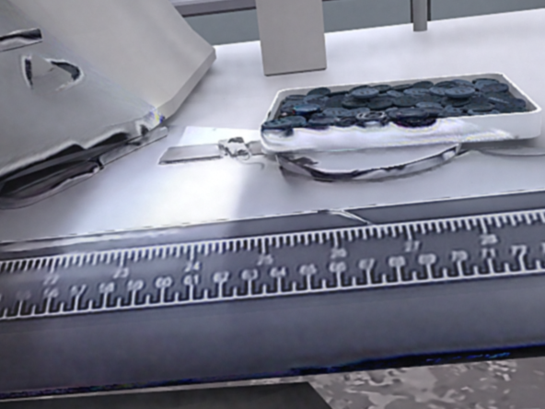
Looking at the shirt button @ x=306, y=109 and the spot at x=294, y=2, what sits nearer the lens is the shirt button @ x=306, y=109.
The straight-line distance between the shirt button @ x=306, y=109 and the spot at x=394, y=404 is 102.2 centimeters.
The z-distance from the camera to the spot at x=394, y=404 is 120.7 centimeters.
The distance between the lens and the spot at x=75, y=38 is 32.8 centimeters.
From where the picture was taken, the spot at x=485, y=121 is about 27.4 centimeters away.
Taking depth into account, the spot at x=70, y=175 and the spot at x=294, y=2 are 25.0 centimeters apart.
